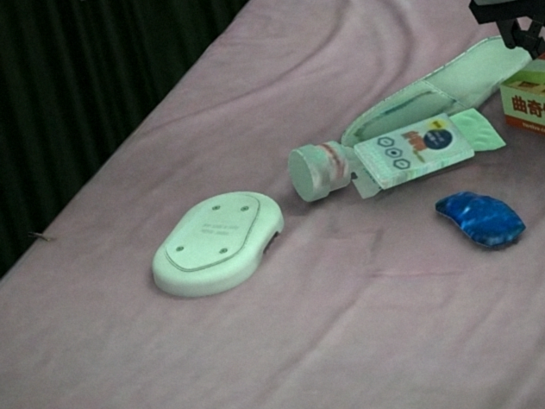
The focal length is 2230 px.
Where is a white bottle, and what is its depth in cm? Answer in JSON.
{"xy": [338, 160], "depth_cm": 224.4}
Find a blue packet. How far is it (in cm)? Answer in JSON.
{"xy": [491, 212], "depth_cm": 214.2}
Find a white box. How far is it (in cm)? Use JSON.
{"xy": [395, 168], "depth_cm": 226.1}
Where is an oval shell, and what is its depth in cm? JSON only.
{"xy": [191, 278], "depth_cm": 214.4}
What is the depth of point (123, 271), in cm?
221.5
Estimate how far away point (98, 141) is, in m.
3.030
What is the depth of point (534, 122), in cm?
228.8
